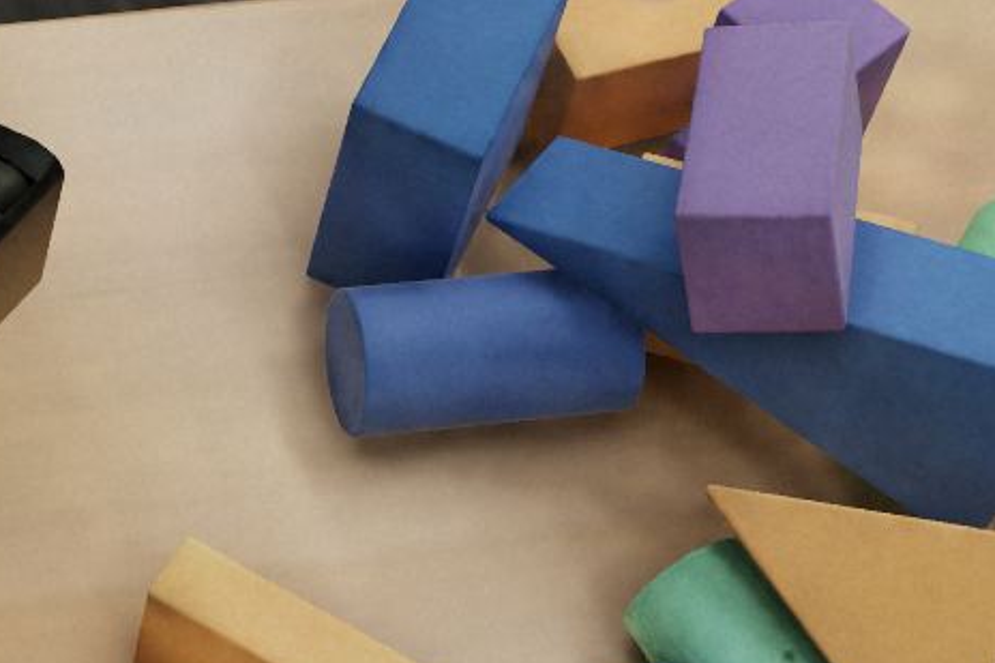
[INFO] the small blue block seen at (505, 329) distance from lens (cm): 82
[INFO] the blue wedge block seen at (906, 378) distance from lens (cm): 78
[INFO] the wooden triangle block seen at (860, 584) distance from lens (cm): 77
